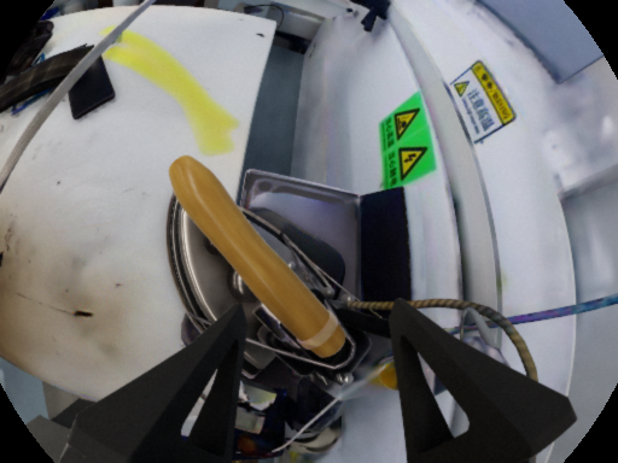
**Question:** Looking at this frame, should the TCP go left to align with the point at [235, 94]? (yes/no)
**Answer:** Yes.

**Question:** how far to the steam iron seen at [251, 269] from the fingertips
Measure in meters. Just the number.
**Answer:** 0.067

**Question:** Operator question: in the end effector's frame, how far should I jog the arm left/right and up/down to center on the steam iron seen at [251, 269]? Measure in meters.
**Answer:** left by 0.040, then down by 0.017

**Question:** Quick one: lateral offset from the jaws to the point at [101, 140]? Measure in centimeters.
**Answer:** left by 28.4

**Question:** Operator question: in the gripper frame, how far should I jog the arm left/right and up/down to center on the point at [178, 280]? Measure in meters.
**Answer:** left by 0.136, then down by 0.070

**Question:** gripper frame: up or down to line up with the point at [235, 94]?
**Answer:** up

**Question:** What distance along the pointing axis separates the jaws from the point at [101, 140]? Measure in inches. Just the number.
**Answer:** 7.2

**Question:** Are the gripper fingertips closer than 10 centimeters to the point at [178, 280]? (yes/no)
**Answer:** No.

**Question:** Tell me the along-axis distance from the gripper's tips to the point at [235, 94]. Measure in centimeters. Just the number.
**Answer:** 31.7

